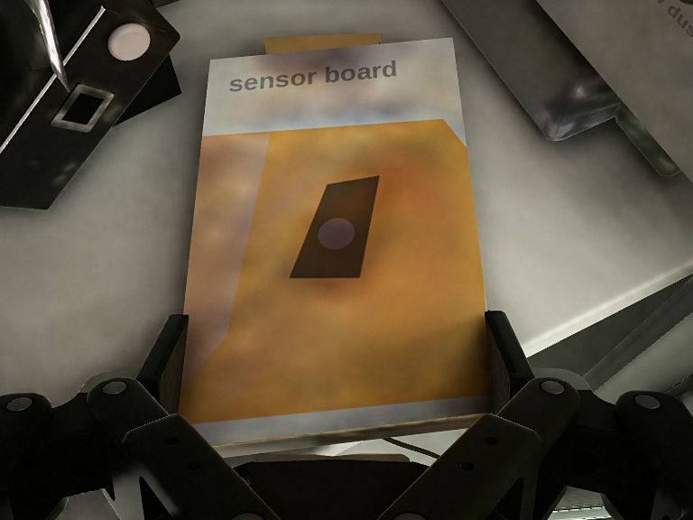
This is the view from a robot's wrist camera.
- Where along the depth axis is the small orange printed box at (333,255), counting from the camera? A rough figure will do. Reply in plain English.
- The depth is 20 cm.
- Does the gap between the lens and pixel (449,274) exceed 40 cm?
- nope
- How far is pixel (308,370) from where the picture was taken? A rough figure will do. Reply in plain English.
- Somewhere near 18 cm.
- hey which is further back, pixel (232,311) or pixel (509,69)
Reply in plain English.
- It's pixel (509,69).
